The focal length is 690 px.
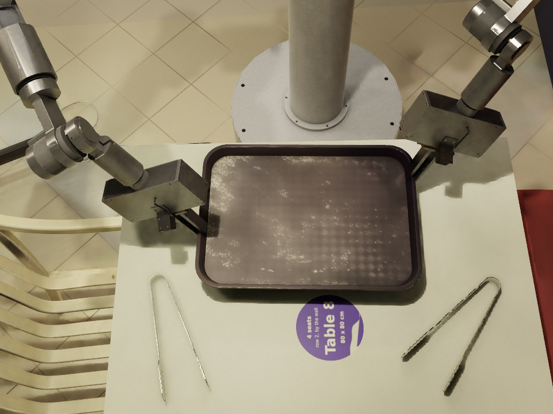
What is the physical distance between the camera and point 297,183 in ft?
4.434

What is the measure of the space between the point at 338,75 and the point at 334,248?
2.232ft

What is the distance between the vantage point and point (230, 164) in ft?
4.510

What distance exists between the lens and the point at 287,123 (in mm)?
2013

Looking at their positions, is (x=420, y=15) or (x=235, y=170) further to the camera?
(x=420, y=15)

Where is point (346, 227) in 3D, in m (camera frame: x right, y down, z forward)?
(0.133, 0.040, 1.305)

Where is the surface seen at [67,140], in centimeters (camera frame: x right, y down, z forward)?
(-31.9, -10.2, 104.4)

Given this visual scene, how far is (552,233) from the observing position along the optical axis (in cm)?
163.1

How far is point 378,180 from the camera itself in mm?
1350

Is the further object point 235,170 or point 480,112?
point 235,170

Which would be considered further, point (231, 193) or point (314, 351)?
point (231, 193)

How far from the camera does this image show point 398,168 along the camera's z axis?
1362 mm

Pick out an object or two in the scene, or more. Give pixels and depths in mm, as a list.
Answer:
- dark brown tray (324, 202): 1330 mm

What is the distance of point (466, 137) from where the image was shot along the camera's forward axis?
48.69 inches

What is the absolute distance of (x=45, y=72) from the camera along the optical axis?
106.2 centimetres

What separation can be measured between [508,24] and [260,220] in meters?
0.556

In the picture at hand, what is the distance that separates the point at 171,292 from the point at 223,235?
14.6 cm

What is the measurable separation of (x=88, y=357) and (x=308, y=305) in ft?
2.062
